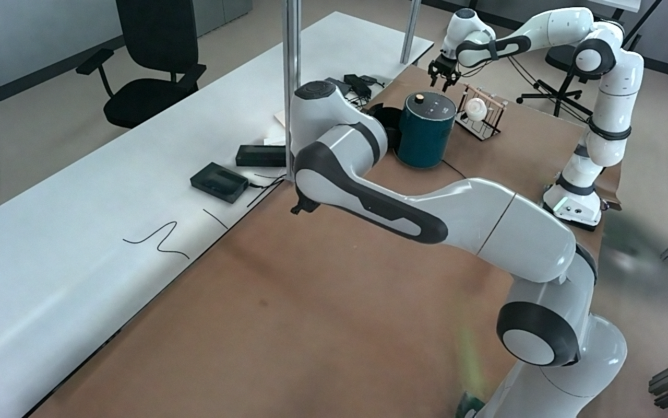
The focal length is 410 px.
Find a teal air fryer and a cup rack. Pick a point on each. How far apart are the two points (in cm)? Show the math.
Teal air fryer: at (418, 124), depth ≈ 163.5 cm
Cup rack: at (483, 131), depth ≈ 202.4 cm
Difference across the image ≈ 40.4 cm
Depth difference = 202.4 - 163.5 = 38.9 cm
Total distance = sqrt(difference across the image^2 + depth difference^2) = sqrt(40.4^2 + 38.9^2) = 56.1 cm
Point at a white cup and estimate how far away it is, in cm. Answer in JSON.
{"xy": [475, 108], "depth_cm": 191.1}
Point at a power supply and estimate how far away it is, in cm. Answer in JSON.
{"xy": [255, 151], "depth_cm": 176.1}
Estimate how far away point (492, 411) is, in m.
0.906
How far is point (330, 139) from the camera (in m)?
0.634
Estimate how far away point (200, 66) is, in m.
2.368
